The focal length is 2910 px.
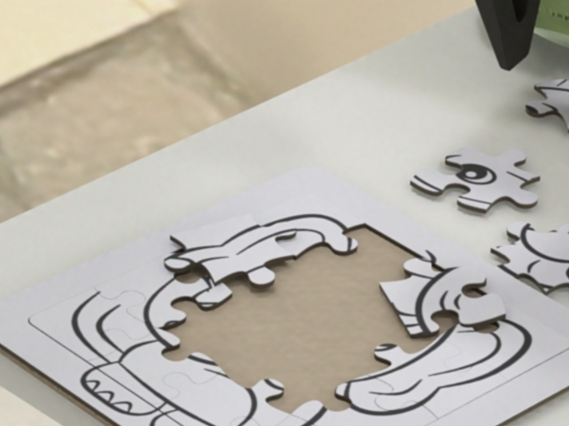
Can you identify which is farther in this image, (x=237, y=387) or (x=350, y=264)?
(x=350, y=264)

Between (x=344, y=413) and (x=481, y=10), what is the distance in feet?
0.569

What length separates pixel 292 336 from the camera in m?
0.791

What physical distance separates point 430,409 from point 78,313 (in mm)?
103

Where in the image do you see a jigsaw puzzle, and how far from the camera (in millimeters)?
(67, 324), 790 millimeters

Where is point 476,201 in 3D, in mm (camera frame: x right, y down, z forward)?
(56, -3, 853)

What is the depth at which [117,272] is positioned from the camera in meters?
0.813

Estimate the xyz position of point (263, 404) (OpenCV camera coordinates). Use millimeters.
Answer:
(-5, 50, 760)

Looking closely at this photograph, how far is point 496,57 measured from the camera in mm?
895

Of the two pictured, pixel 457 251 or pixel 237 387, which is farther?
pixel 457 251

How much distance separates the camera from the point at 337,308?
804 millimetres

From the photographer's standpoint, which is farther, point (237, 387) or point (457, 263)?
point (457, 263)

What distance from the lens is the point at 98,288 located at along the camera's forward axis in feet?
2.641

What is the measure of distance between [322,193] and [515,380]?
10.6 centimetres

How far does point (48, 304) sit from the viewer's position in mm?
798

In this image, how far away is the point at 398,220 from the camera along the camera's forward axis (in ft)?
2.759

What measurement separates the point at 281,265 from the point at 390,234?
3.5cm

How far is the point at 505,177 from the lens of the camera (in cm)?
86.6
